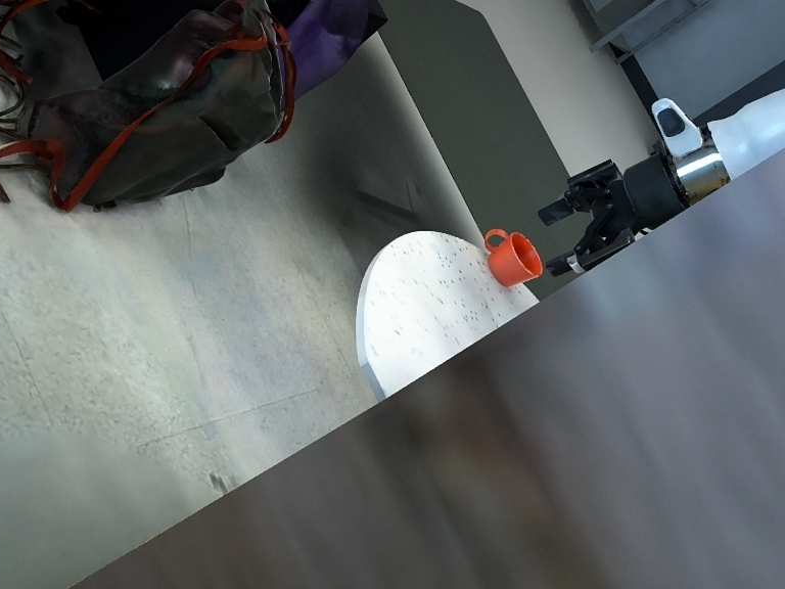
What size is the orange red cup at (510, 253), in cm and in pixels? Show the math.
Real size ≈ 6.5 cm
Endpoints: (501, 230), (522, 283)
Size in the image = √((522 - 501)² + (283 - 230)²) = 57 px
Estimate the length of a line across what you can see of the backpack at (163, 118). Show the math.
Real size ≈ 40.7 cm
Endpoints: (50, 184), (290, 46)
Size in the image = √((290 - 50)² + (184 - 46)²) = 277 px
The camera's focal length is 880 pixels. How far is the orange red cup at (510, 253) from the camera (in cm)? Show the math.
Depth = focal length × real size / size in the image = 880 × 6.5 / 57 = 100.4 cm
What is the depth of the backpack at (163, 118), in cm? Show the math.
Depth = focal length × real size / size in the image = 880 × 40.7 / 277 = 129.3 cm
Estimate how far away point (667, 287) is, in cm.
61.6
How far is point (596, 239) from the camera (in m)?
0.953
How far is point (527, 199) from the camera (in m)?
2.800
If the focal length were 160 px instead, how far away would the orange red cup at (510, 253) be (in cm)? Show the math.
Depth = focal length × real size / size in the image = 160 × 6.5 / 57 = 18.2 cm
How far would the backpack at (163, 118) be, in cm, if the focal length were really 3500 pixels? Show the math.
Depth = focal length × real size / size in the image = 3500 × 40.7 / 277 = 514.3 cm
